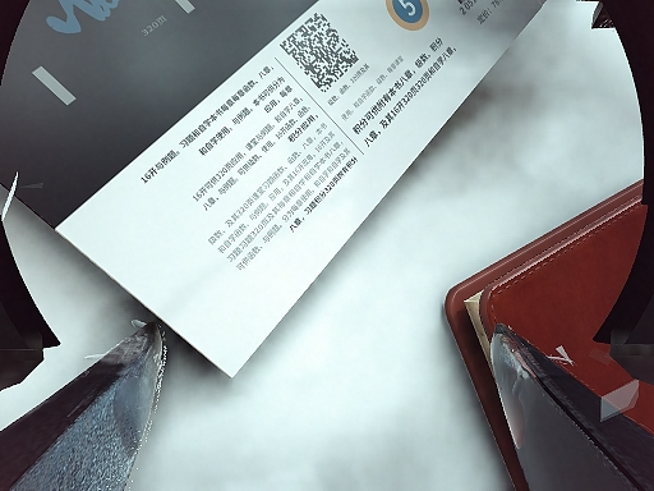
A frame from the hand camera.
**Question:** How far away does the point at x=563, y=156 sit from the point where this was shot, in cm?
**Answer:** 19.2 cm or so.

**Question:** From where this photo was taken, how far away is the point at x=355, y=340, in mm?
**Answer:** I'd say 146 mm.

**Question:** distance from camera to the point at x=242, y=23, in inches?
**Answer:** Roughly 4.5 in.

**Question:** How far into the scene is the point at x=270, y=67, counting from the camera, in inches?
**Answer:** 4.6 in, roughly.

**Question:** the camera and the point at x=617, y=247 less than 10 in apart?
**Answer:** yes

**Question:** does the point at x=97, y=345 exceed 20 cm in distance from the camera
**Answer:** no

